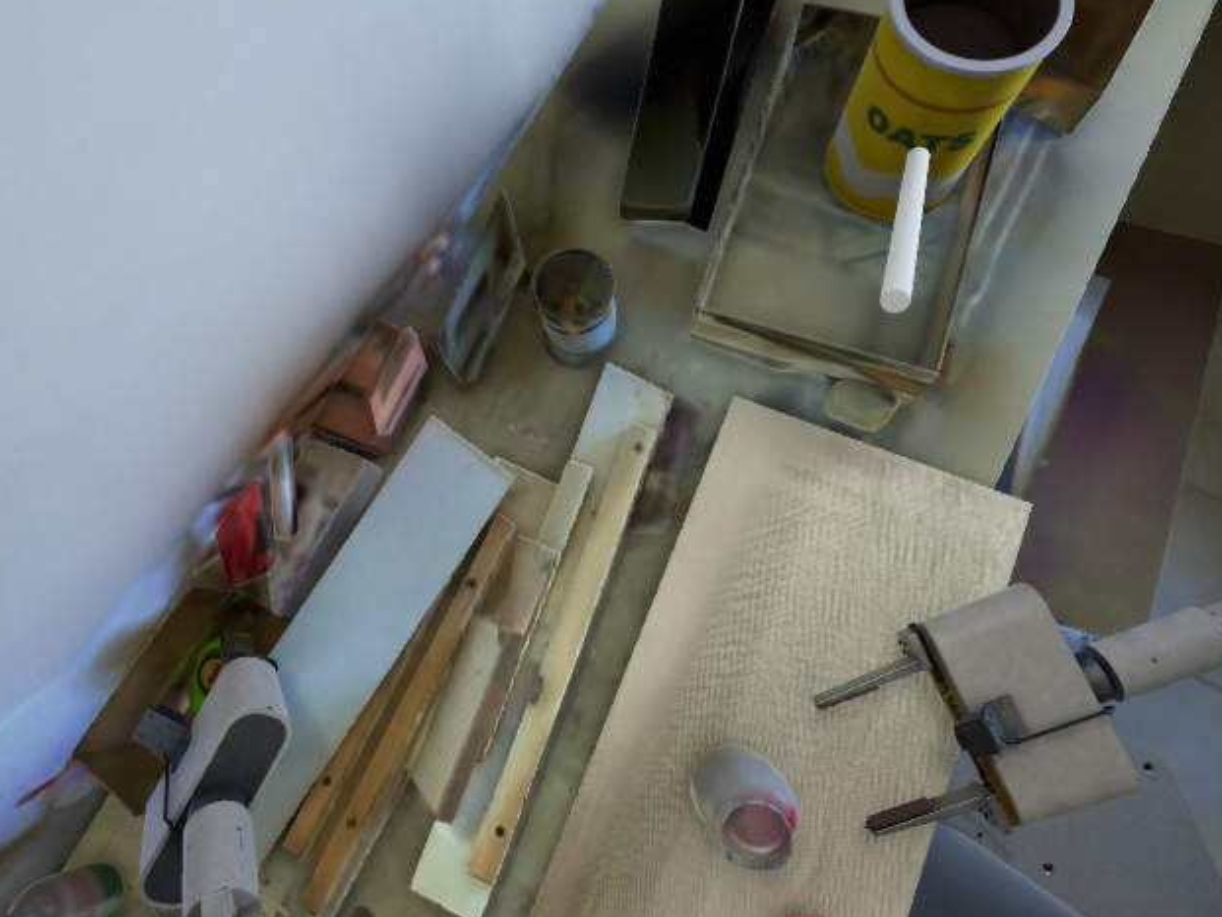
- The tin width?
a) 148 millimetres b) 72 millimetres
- b
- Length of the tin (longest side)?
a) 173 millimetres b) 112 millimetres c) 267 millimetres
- b
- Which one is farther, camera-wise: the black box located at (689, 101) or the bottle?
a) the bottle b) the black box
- b
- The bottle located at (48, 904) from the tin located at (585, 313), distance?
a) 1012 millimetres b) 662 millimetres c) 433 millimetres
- b
